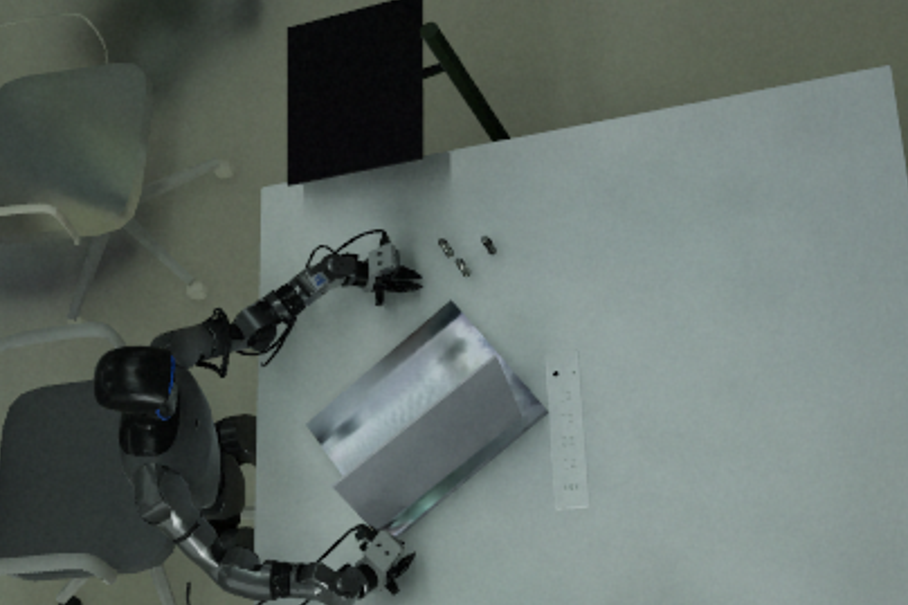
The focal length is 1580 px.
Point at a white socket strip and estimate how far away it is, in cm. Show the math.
Position in the image: (560, 376)
Edge pixels: (562, 350), (572, 508)
Apparent span = sqrt((572 - 562)^2 + (508 - 350)^2) = 158 px
Actual span: about 29.1 cm
Depth = focal length * actual span / apparent span = 1580 * 29.1 / 158 = 291.0 cm
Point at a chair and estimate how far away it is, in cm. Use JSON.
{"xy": [52, 484], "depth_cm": 349.6}
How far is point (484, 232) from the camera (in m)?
3.017
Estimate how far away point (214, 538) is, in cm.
270.3
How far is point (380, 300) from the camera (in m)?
2.983
